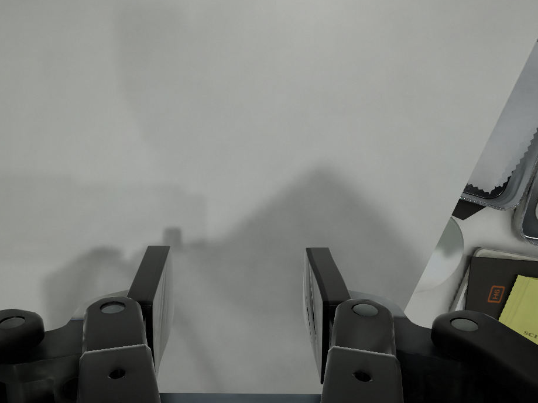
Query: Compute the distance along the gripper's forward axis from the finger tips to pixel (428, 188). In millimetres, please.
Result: Roughly 51 millimetres.
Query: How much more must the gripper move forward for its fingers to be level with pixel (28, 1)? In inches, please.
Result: Around 2.3 inches forward.
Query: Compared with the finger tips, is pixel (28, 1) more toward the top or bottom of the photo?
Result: Pixel (28, 1) is closer to the top edge than the finger tips.
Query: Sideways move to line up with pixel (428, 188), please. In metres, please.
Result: About 0.073 metres right.
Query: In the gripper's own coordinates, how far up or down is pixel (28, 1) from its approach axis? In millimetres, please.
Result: Go 83 millimetres up.
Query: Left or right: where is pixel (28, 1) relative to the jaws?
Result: left
